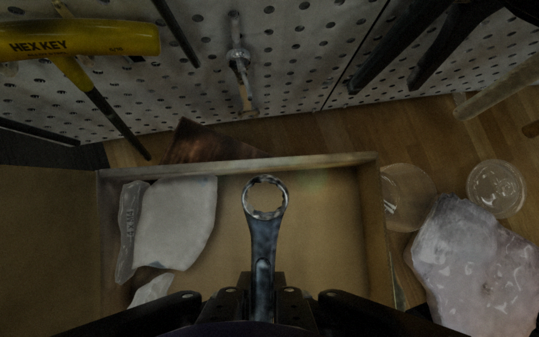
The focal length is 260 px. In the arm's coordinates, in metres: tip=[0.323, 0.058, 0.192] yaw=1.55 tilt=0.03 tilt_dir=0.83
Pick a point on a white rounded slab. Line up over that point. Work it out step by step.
White rounded slab: at (177, 200)
Spot straight below the gripper: (263, 253)
Error right in the picture ≈ -0.077 m
Error up in the picture ≈ 0.052 m
Picture right, in the arm's axes = (cos(yaw), sin(yaw)) = (cos(1.55), sin(1.55)) = (0.021, 1.000)
Picture up, in the arm's axes = (-sin(yaw), cos(yaw)) = (-1.000, 0.021)
Move = error right × picture right + error up × picture up = -0.077 × (0.021, 1.000) + 0.052 × (-1.000, 0.021) = (-0.054, -0.076) m
New position = tip + move = (0.323, 0.058) + (-0.054, -0.076) = (0.269, -0.018) m
Length of the move = √((-0.054)² + (-0.076)²) = 0.093 m
Lined up already (within 0.02 m)? 0.093 ≥ 0.02, so no
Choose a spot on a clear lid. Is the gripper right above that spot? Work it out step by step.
Clear lid: at (486, 182)
Spot straight below the gripper: (263, 253)
Error right in the picture ≈ 0.347 m
Error up in the picture ≈ 0.076 m
Picture right, in the arm's axes = (cos(yaw), sin(yaw)) = (cos(1.55), sin(1.55)) = (0.021, 1.000)
Picture up, in the arm's axes = (-sin(yaw), cos(yaw)) = (-1.000, 0.021)
Move = error right × picture right + error up × picture up = 0.347 × (0.021, 1.000) + 0.076 × (-1.000, 0.021) = (-0.069, 0.349) m
New position = tip + move = (0.323, 0.058) + (-0.069, 0.349) = (0.254, 0.407) m
Length of the move = √((-0.069)² + 0.349²) = 0.356 m
Lined up (within 0.02 m)? 0.356 ≥ 0.02, so no
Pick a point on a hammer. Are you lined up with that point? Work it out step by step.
Hammer: at (515, 83)
Spot straight below the gripper: (263, 253)
Error right in the picture ≈ 0.246 m
Error up in the picture ≈ 0.165 m
Picture right, in the arm's axes = (cos(yaw), sin(yaw)) = (cos(1.55), sin(1.55)) = (0.021, 1.000)
Picture up, in the arm's axes = (-sin(yaw), cos(yaw)) = (-1.000, 0.021)
Move = error right × picture right + error up × picture up = 0.246 × (0.021, 1.000) + 0.165 × (-1.000, 0.021) = (-0.160, 0.249) m
New position = tip + move = (0.323, 0.058) + (-0.160, 0.249) = (0.163, 0.307) m
Length of the move = √((-0.160)² + 0.249²) = 0.296 m
Lined up (within 0.02 m)? 0.296 ≥ 0.02, so no
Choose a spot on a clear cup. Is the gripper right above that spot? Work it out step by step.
Clear cup: at (405, 182)
Spot straight below the gripper: (263, 253)
Error right in the picture ≈ 0.207 m
Error up in the picture ≈ 0.075 m
Picture right, in the arm's axes = (cos(yaw), sin(yaw)) = (cos(1.55), sin(1.55)) = (0.021, 1.000)
Picture up, in the arm's axes = (-sin(yaw), cos(yaw)) = (-1.000, 0.021)
Move = error right × picture right + error up × picture up = 0.207 × (0.021, 1.000) + 0.075 × (-1.000, 0.021) = (-0.071, 0.209) m
New position = tip + move = (0.323, 0.058) + (-0.071, 0.209) = (0.252, 0.267) m
Length of the move = √((-0.071)² + 0.209²) = 0.221 m
Lined up (within 0.02 m)? 0.221 ≥ 0.02, so no
